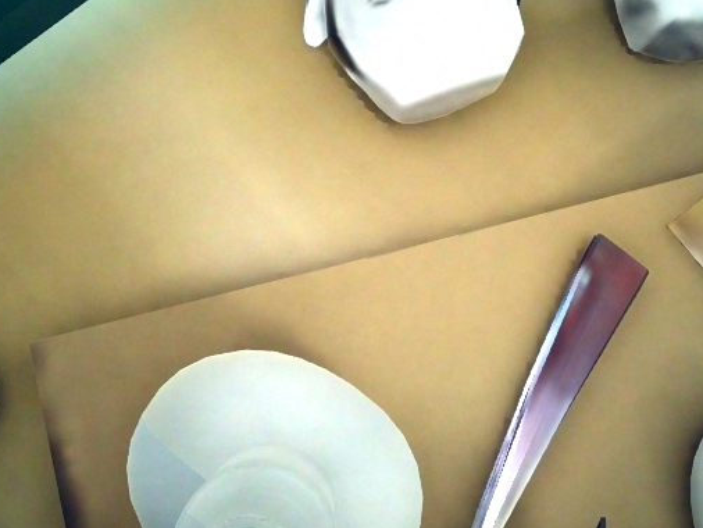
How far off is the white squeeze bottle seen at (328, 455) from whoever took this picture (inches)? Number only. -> 2.9
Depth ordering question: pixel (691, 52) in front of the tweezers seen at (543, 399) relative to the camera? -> No.
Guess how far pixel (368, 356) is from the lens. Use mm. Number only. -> 136
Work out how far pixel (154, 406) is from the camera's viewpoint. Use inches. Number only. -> 3.4
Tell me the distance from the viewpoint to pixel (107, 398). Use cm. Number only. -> 13.2
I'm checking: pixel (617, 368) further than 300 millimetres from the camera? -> No.
